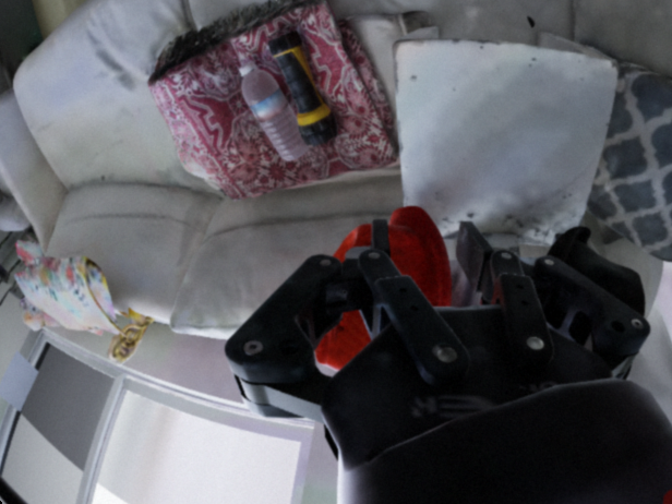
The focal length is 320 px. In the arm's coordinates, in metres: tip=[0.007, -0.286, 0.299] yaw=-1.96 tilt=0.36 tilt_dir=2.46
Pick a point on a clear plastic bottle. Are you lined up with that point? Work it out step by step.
Clear plastic bottle: at (267, 97)
Going straight down, the gripper lands at: (414, 88)
Gap right in the image: about -0.232 m
Gap up in the image: about -0.068 m
Image right, in the arm's axes = (cos(yaw), sin(yaw)) = (cos(-1.96), sin(-1.96)) = (-0.379, -0.925)
Image up, in the arm's axes = (-sin(yaw), cos(yaw)) = (0.925, -0.379)
Move = gap right * image right + gap up * image up = -0.232 * (-0.379, -0.925) + (-0.068) * (0.925, -0.379) = (0.025, 0.240) m
Goal = tip + move = (0.007, -0.286) + (0.025, 0.240) = (0.032, -0.046) m
Distance to move = sqrt(0.025^2 + 0.240^2) = 0.241 m
Lined up (within 0.02 m)? 0.241 >= 0.02, so no
